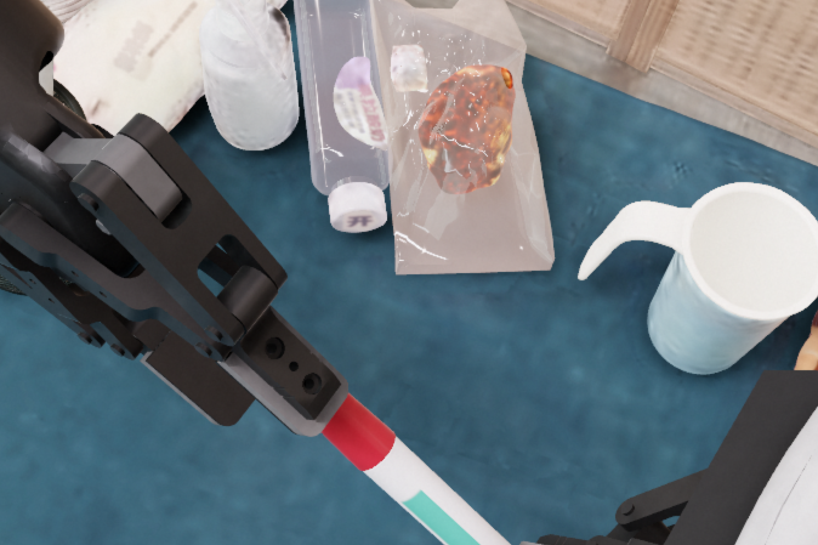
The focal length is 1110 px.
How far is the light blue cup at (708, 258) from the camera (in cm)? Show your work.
True size ≈ 9.4 cm
Endpoints: (648, 201), (779, 325)
Apparent size = sqrt((779 - 648)^2 + (325 - 201)^2) = 180 px
Distance = focal length * true size / apparent size = 1110 * 9.4 / 180 = 58.0 cm
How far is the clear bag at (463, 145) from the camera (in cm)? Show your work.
True size ≈ 15.9 cm
Endpoints: (450, 8), (476, 272)
Apparent size = sqrt((476 - 450)^2 + (272 - 8)^2) = 265 px
Distance = focal length * true size / apparent size = 1110 * 15.9 / 265 = 66.6 cm
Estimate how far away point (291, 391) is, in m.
0.323
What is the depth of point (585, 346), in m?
0.667
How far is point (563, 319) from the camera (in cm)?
67.1
